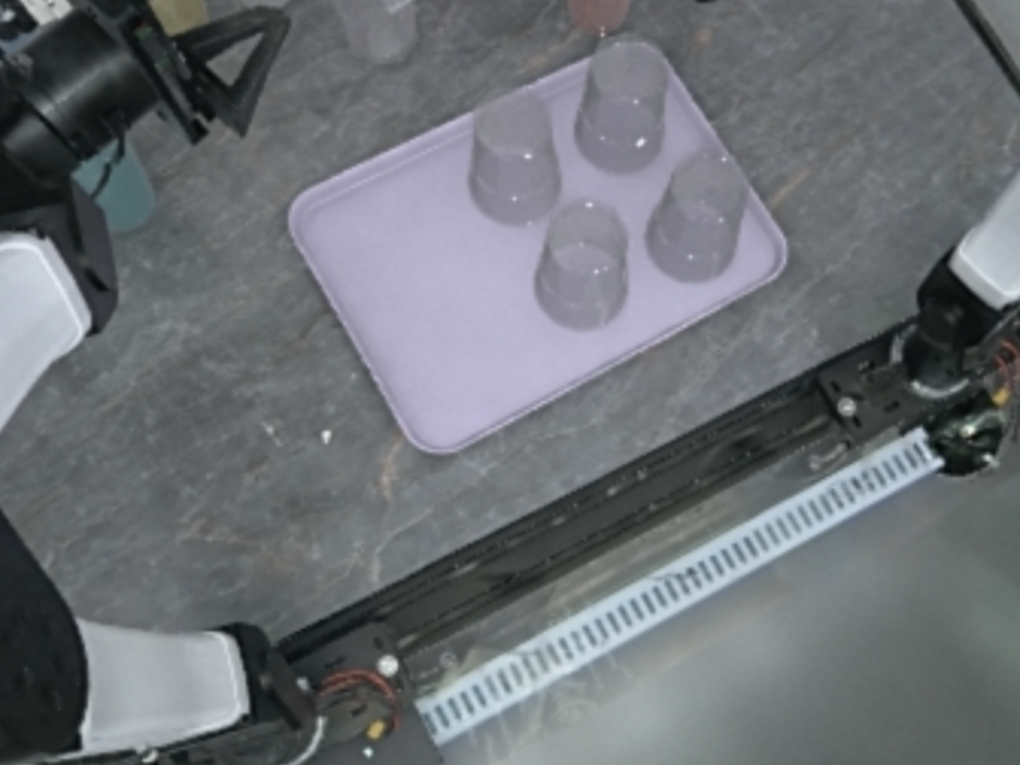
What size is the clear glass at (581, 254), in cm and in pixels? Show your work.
Actual size ≈ 11.2 cm
Opposite edges: (581, 197), (581, 330)
Size in pixels = 330 - 197 = 133 px
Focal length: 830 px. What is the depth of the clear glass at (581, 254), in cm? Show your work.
Distance from the camera = focal length × actual size / size in pixels = 830 × 11.2 / 133 = 69.9 cm
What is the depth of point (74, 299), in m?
0.400
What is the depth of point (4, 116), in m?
0.419
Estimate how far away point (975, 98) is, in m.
0.814
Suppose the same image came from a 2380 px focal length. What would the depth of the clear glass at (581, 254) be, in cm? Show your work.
Distance from the camera = focal length × actual size / size in pixels = 2380 × 11.2 / 133 = 200.4 cm
